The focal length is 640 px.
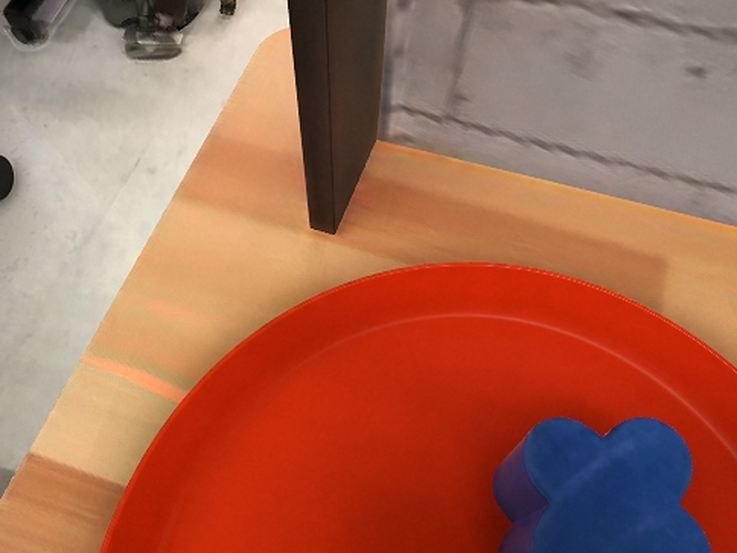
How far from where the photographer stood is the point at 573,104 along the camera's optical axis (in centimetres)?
19.3

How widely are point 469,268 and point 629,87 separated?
0.225 ft

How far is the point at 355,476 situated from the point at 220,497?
0.119 ft

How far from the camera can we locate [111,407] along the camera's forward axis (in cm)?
18.6

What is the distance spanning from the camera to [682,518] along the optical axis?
130 mm

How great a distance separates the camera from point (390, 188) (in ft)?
0.724

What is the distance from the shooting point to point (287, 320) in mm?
180

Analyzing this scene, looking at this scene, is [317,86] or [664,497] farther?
[317,86]

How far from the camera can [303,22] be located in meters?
0.142

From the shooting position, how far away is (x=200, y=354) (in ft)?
0.635

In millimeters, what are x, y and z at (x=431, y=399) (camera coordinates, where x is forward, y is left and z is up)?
(181, -18, -35)

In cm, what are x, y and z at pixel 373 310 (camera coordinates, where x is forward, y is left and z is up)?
(18.9, -0.2, -1.0)

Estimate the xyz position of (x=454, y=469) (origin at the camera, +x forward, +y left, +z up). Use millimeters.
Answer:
(172, -23, -52)

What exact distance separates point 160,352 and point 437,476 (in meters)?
0.090

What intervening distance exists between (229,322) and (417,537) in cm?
8.4

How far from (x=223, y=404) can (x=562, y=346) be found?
99 mm

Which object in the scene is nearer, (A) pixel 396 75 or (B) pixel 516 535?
(B) pixel 516 535

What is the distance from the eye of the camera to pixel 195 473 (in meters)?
0.171

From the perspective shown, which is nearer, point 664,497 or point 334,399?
point 664,497

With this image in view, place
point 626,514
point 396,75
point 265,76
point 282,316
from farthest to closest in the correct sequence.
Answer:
point 265,76, point 396,75, point 282,316, point 626,514

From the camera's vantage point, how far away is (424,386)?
0.183m

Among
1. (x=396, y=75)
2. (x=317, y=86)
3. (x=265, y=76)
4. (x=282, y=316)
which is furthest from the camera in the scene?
(x=265, y=76)
